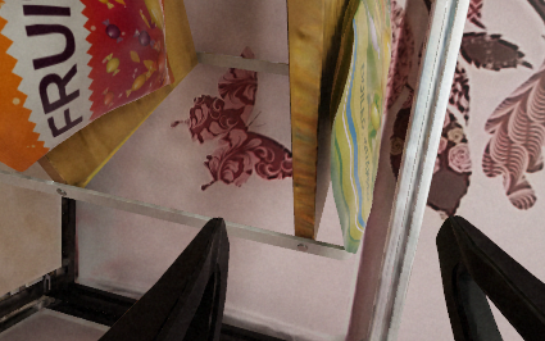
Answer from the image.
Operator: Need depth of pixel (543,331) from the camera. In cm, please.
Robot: 6.0 cm
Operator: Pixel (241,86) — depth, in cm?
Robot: 42.5 cm
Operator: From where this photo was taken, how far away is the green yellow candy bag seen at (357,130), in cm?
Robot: 15.4 cm
